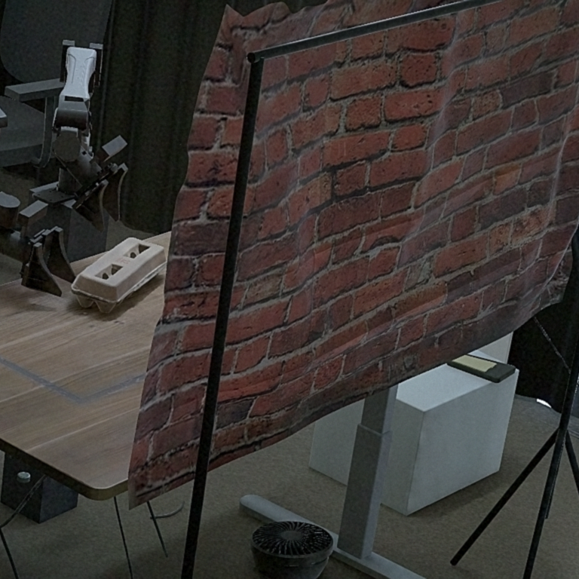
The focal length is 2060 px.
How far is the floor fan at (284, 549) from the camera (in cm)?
510.0
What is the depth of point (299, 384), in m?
4.019
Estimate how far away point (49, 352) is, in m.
4.135
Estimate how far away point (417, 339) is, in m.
4.341
